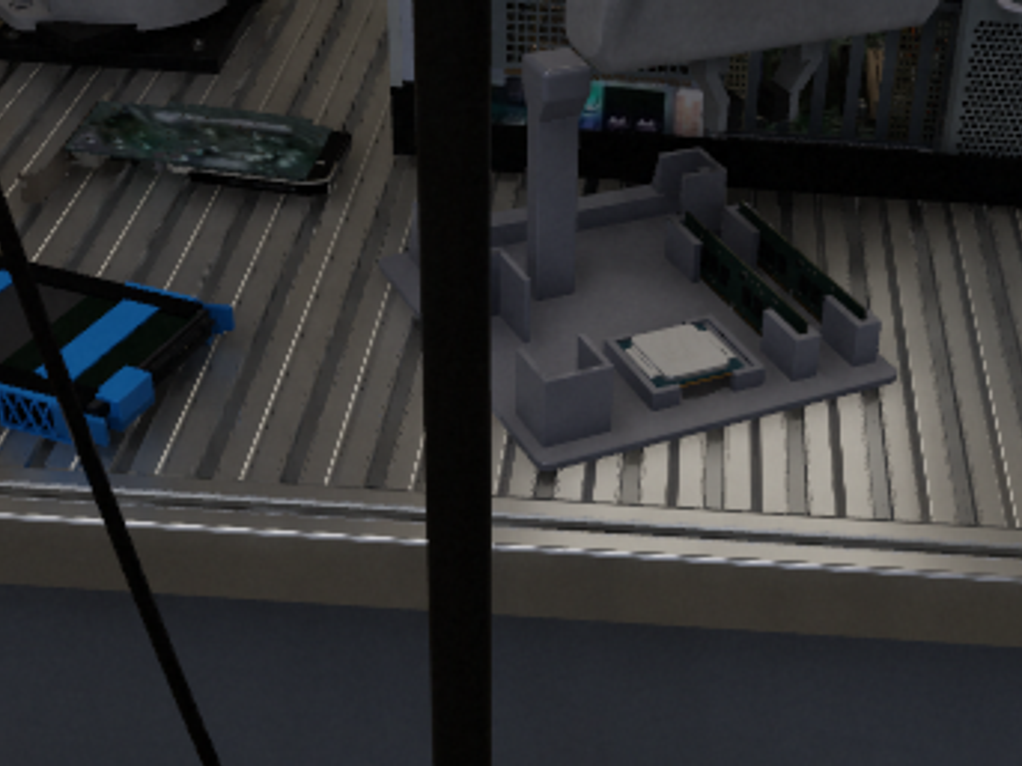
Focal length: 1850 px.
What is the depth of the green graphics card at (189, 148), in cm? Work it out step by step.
True size ≈ 17.5 cm
Opposite edges: (56, 152), (350, 145)
Size in the image = sqrt((350 - 56)^2 + (152 - 145)^2) = 294 px
Distance = focal length * true size / size in the image = 1850 * 17.5 / 294 = 110.1 cm
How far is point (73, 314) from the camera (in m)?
0.94
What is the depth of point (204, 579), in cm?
85.4
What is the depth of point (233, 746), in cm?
93.6
